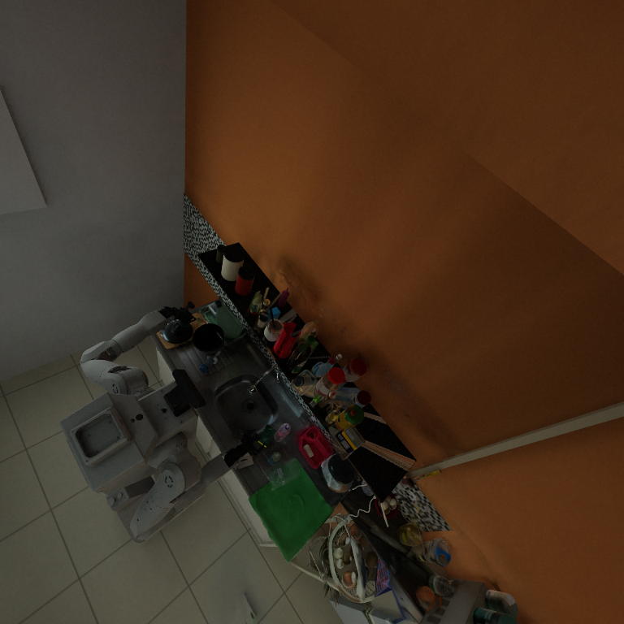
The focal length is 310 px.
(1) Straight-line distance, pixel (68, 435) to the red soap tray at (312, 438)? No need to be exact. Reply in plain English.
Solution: Between pixel (68, 435) and the red soap tray at (312, 438), the distance is 1.4 m.
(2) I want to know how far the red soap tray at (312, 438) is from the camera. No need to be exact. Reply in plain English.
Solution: The distance between the lens and the red soap tray at (312, 438) is 2.0 m.
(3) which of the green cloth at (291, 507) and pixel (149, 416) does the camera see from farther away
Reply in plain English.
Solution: Looking at the green cloth at (291, 507) and pixel (149, 416), the one further back is the green cloth at (291, 507).
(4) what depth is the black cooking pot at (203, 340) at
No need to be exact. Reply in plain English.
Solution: The estimated depth of the black cooking pot at (203, 340) from the camera is 2.2 m.
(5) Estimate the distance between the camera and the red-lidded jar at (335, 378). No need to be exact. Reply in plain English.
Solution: The picture puts the red-lidded jar at (335, 378) at a depth of 1.3 m.
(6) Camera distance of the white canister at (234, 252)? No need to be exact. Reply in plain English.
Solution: The white canister at (234, 252) has a depth from the camera of 1.6 m.
